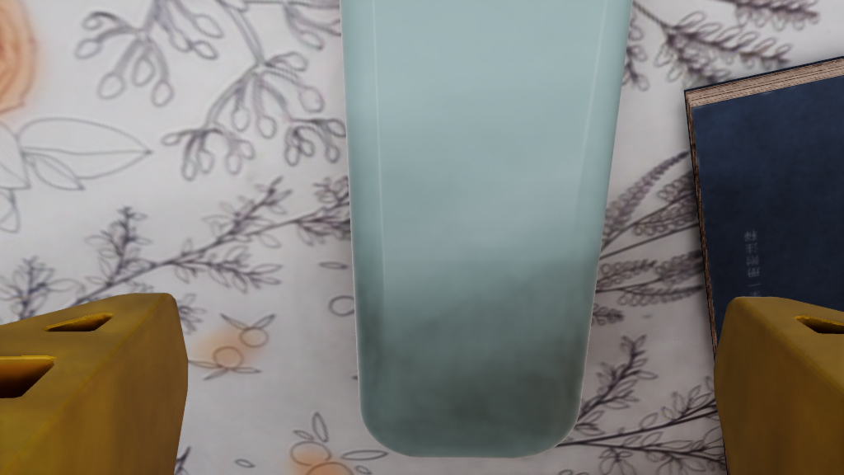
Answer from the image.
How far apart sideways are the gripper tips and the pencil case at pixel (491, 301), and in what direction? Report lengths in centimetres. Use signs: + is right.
0.8

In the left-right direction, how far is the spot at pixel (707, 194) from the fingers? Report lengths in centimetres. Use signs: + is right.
5.3

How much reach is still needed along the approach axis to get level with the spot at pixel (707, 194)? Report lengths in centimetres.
7.8

